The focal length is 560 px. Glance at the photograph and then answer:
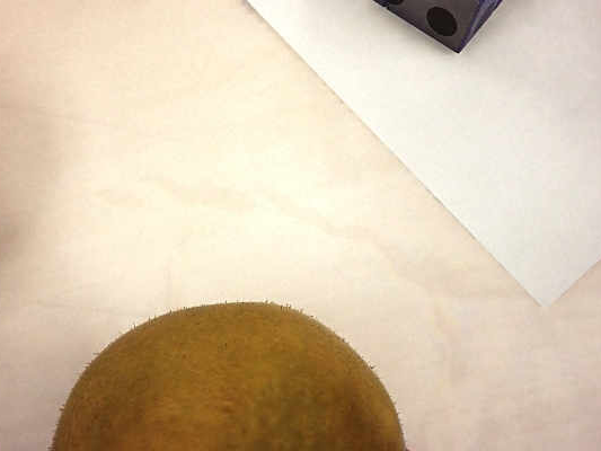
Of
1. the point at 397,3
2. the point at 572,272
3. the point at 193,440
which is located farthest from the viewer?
the point at 397,3

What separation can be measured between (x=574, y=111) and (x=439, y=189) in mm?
51

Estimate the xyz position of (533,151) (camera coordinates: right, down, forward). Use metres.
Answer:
(0.070, -0.022, 0.170)

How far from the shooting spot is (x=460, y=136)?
0.17m

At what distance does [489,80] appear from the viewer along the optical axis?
17.8 cm

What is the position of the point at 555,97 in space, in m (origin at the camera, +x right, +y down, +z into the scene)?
(0.080, -0.040, 0.176)

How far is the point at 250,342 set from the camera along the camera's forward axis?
0.08 meters

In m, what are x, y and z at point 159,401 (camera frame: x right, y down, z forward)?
(-0.018, 0.023, 0.073)

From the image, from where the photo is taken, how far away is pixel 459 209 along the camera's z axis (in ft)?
0.54

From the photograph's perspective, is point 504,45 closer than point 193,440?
No

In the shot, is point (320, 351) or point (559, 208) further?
point (559, 208)

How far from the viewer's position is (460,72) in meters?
0.18

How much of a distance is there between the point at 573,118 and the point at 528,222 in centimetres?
3.8

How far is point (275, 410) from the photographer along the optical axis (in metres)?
0.07

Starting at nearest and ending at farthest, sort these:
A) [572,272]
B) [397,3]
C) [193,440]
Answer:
[193,440]
[572,272]
[397,3]

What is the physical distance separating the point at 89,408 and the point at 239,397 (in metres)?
0.02

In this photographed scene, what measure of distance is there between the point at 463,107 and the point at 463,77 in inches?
0.43

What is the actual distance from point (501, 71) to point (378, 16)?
0.143 feet

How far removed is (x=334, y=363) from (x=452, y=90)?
0.398ft

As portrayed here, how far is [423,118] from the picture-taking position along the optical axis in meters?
0.17

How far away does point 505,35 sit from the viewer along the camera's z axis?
18.3 cm

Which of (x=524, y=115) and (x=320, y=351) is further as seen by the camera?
(x=524, y=115)

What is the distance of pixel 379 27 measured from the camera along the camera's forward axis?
0.18m
